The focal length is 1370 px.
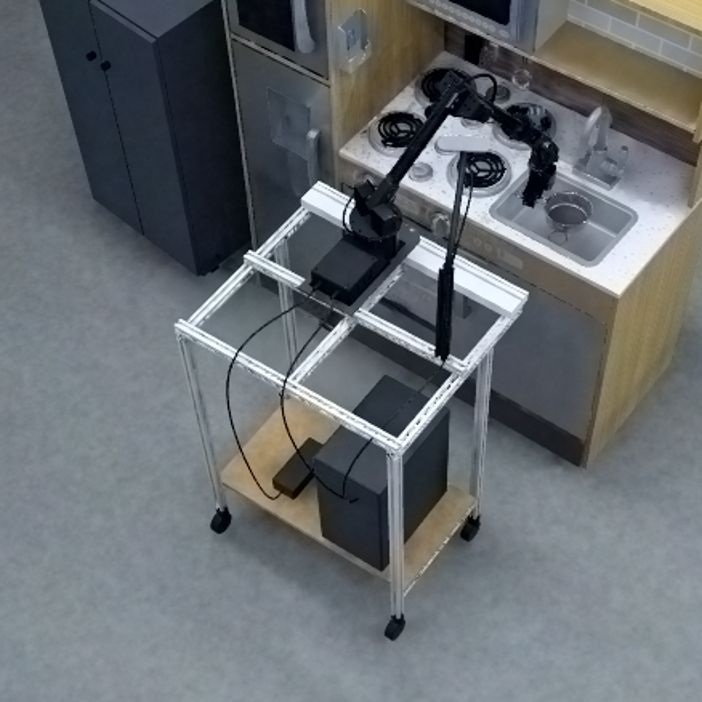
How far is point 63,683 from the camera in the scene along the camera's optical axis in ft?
9.500

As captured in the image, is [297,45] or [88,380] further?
[88,380]

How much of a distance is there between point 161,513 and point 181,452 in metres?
0.174

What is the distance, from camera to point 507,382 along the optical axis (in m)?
3.148

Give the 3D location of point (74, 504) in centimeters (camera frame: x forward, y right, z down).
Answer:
(318.2, -64.5, 35.6)

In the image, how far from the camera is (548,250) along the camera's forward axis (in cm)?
278.5

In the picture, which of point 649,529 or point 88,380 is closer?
point 649,529

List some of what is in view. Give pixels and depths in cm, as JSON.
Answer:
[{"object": "grey door", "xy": [294, 16], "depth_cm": 279.5}]

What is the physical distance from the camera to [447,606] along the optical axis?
2978 millimetres

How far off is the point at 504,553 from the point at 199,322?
92.2cm

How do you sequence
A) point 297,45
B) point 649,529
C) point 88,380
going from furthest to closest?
point 88,380
point 649,529
point 297,45

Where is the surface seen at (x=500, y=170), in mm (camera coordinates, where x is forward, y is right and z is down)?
(2911, 310, -368)

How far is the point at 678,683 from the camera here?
2843 millimetres

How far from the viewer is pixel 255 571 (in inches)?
120.14

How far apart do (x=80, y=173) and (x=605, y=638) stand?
6.355 ft

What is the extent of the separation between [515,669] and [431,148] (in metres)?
1.119

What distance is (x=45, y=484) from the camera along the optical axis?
3.219 meters

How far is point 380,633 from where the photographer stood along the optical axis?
2.942 meters
